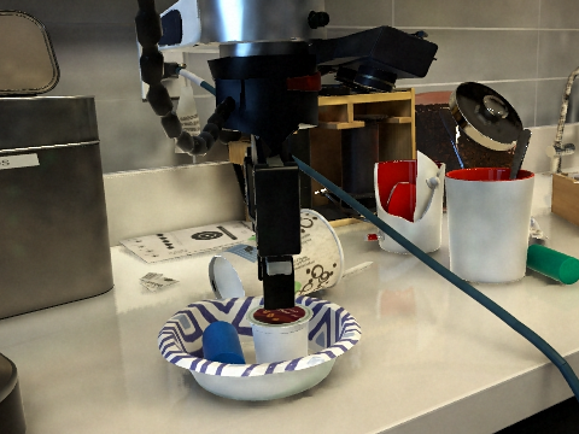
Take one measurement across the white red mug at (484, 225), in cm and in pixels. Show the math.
Actual size ≈ 8.1 cm
Opposite edges: (447, 225), (529, 225)
Size in pixels = 529 - 447 = 82 px
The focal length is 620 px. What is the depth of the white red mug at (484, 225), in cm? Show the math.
Distance = focal length × actual size / size in pixels = 620 × 8.1 / 82 = 61.2 cm
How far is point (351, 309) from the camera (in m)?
0.595
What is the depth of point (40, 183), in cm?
61.4
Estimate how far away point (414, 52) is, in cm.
37.9
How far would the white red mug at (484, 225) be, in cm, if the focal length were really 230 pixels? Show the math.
Distance = focal length × actual size / size in pixels = 230 × 8.1 / 82 = 22.7 cm
